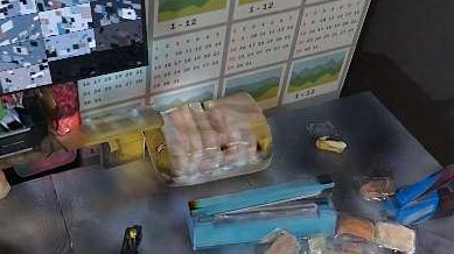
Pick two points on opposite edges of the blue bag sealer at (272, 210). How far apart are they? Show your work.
Actual size ≈ 43.1 cm
Edges: (186, 220), (333, 204)
Size in the image = √((333 - 186)² + (220 - 204)²) = 148 px
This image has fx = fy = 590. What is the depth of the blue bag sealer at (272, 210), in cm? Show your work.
Depth = focal length × actual size / size in the image = 590 × 43.1 / 148 = 171.8 cm
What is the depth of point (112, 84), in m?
1.735
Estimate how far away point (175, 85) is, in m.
1.839
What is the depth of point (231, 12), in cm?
173.1
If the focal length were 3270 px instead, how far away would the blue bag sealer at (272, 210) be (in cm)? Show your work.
Depth = focal length × actual size / size in the image = 3270 × 43.1 / 148 = 952.3 cm
